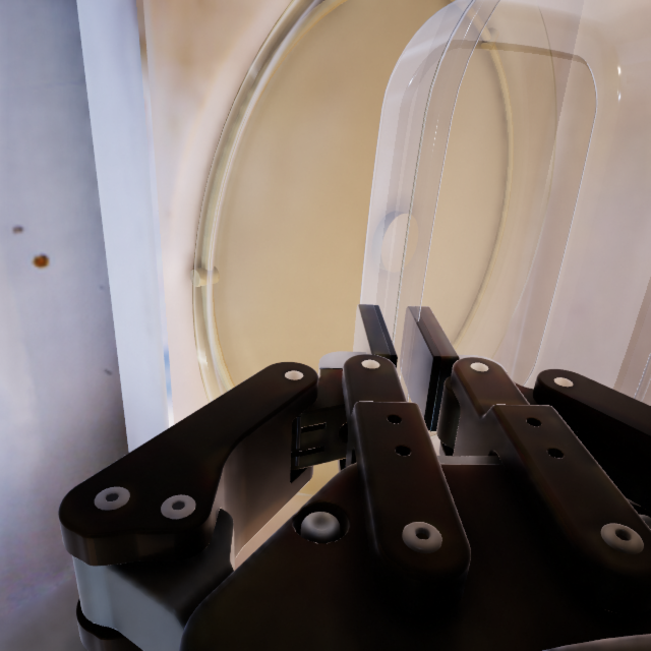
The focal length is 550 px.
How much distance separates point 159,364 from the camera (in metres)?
0.193

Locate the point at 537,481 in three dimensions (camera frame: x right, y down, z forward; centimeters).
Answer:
(3.2, 2.3, 8.3)

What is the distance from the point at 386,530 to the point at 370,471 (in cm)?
1.2

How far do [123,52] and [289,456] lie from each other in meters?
0.124

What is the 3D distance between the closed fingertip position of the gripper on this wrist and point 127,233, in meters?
0.093

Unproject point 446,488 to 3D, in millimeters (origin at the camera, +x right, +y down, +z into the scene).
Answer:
(17, 23, 79)

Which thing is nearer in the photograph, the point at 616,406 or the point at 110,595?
the point at 110,595

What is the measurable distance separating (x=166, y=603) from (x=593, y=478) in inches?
2.50

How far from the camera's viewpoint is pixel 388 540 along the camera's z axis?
6.9 cm

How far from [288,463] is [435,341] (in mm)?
52

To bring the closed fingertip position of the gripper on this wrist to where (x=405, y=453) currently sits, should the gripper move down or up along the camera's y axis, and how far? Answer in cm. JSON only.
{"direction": "down", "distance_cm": 1.8}

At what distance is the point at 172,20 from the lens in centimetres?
15.5

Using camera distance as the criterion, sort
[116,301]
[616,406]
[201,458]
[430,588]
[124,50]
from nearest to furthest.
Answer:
[430,588] < [201,458] < [616,406] < [124,50] < [116,301]

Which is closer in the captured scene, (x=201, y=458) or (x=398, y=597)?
(x=398, y=597)

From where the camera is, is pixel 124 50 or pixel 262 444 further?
pixel 124 50

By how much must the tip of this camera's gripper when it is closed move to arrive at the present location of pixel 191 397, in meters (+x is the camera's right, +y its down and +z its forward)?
(-0.069, 0.024, 0.034)

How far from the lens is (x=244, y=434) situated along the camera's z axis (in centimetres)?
9.7

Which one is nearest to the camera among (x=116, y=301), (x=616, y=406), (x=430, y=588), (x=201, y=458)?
(x=430, y=588)

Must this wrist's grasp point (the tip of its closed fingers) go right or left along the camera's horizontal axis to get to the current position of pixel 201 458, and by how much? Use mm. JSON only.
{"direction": "left", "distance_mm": 40}

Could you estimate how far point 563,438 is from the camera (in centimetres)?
9.2

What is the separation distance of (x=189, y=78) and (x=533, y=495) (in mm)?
146

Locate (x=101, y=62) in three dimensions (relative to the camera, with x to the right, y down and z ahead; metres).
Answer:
(-0.068, -0.080, 0.167)

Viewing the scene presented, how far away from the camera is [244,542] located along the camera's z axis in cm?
10.6

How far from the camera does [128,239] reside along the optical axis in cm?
18.5

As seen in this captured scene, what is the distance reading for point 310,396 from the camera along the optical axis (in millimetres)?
115

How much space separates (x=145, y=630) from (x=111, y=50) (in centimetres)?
15.4

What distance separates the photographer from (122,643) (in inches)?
3.27
